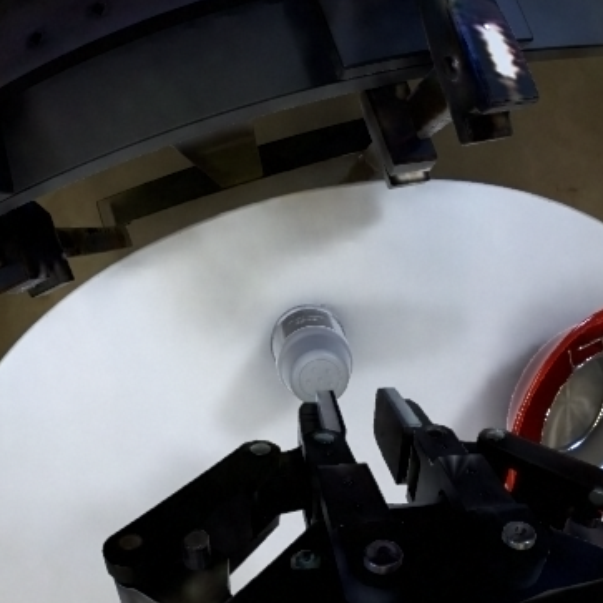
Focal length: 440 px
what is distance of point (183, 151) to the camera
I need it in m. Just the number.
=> 0.470
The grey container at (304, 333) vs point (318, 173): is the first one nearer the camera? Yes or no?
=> yes
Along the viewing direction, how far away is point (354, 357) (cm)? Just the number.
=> 27.4
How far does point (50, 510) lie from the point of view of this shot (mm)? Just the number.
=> 280
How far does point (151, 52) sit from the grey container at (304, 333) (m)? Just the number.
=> 0.143
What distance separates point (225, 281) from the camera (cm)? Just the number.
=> 26.1
